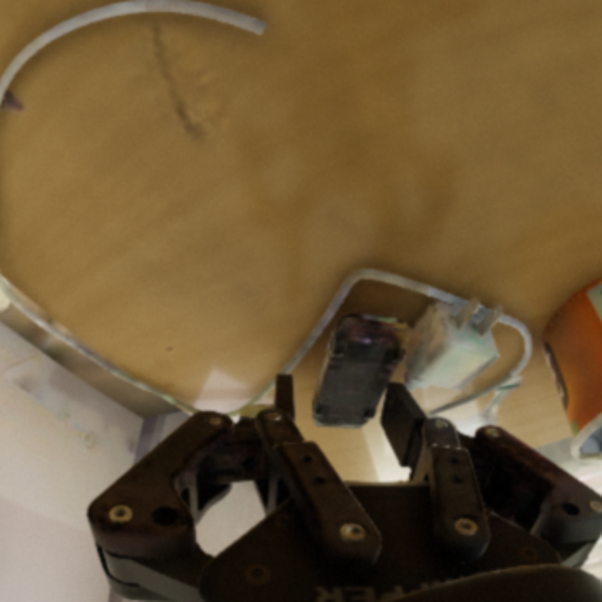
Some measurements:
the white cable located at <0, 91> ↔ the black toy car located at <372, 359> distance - 179 mm
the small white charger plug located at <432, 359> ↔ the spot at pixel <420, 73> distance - 107 mm
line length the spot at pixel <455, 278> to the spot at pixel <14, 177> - 183 mm
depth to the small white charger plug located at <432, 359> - 151 mm
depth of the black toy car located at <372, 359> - 162 mm
